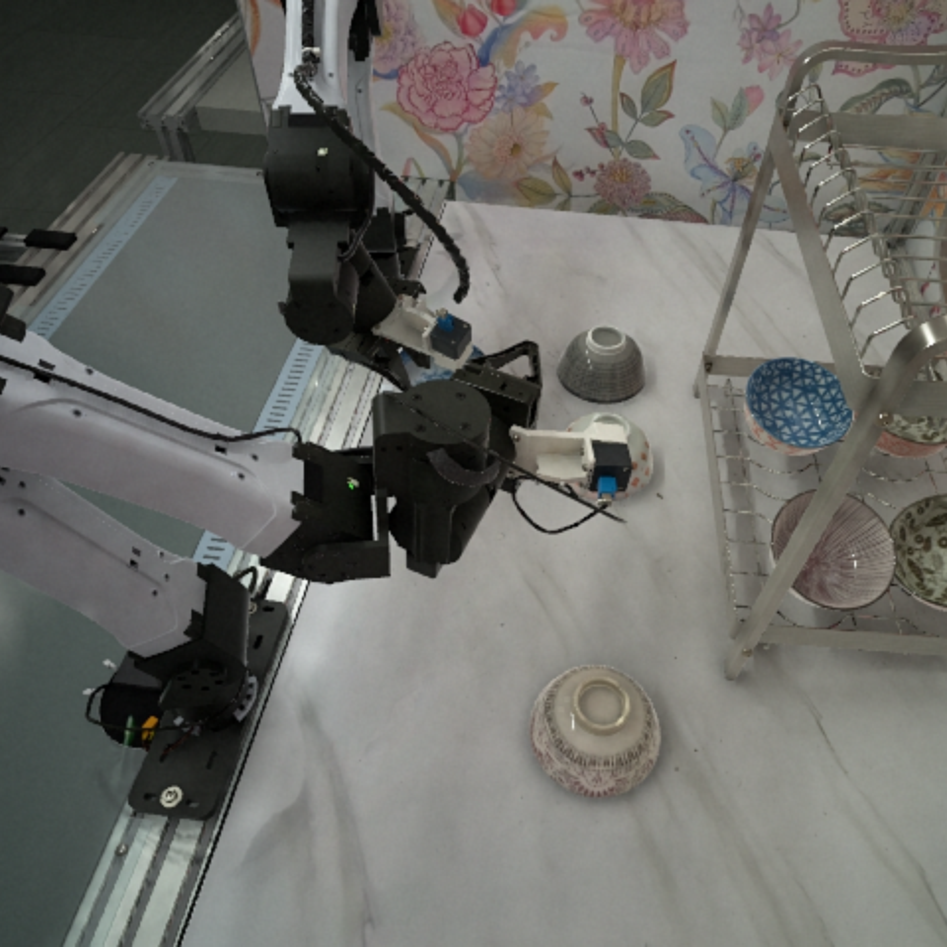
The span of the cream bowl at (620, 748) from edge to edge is 4.3 inches.
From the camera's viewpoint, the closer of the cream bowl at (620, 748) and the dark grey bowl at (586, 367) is the cream bowl.
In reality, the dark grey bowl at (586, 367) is 4.2 inches wide.
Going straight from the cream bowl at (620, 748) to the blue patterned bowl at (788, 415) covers 17.2 inches.
